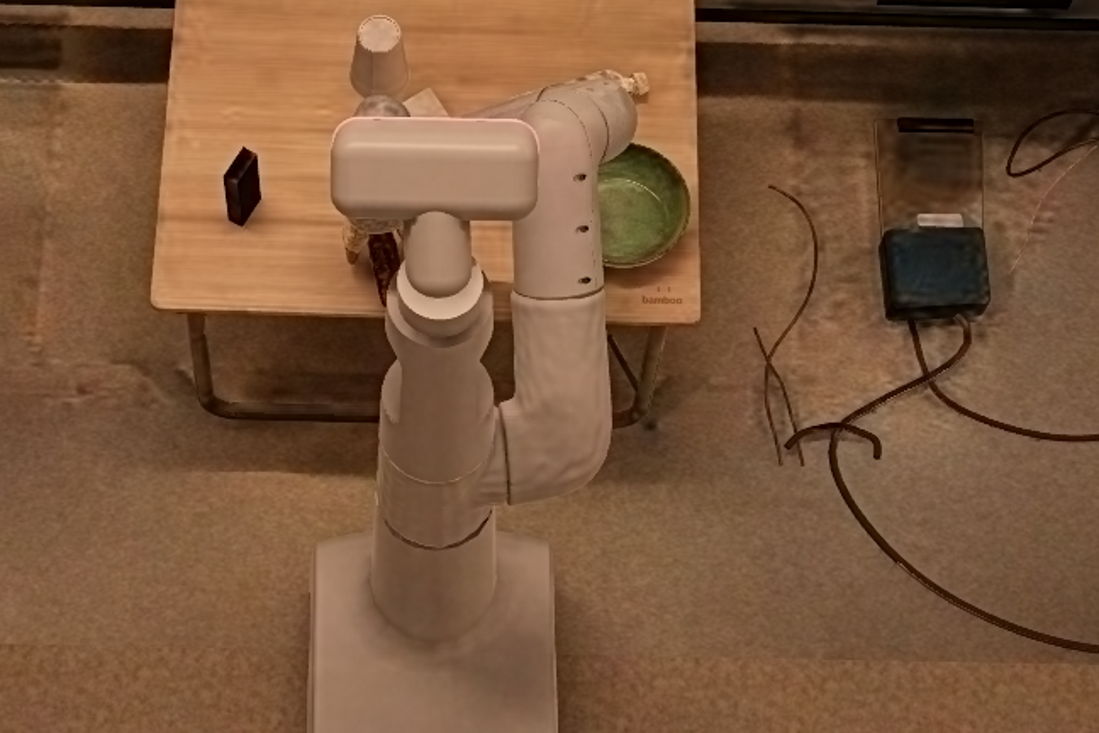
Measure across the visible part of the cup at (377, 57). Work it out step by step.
Real size: about 7.7 cm
Edges: (353, 57), (404, 57)
Size in the image = 404 - 353 = 51 px
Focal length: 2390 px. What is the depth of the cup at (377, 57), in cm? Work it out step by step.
Distance from the camera = focal length * real size / size in the image = 2390 * 7.7 / 51 = 360.8 cm
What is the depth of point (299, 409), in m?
3.859
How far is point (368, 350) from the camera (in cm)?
393.4
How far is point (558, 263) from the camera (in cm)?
290.2
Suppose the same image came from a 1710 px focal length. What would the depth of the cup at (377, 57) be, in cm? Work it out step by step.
Distance from the camera = focal length * real size / size in the image = 1710 * 7.7 / 51 = 258.2 cm
